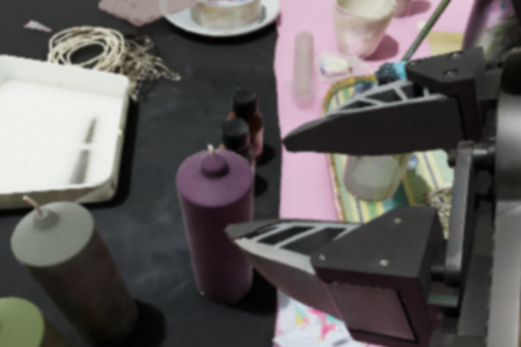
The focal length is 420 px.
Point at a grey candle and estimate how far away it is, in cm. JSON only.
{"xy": [71, 241], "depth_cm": 19.0}
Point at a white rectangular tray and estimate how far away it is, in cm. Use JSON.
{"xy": [25, 144], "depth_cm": 37.1}
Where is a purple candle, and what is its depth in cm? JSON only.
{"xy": [218, 200], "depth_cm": 20.2}
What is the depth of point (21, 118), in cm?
39.1
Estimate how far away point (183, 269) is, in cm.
30.0
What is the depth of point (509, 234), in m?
0.100
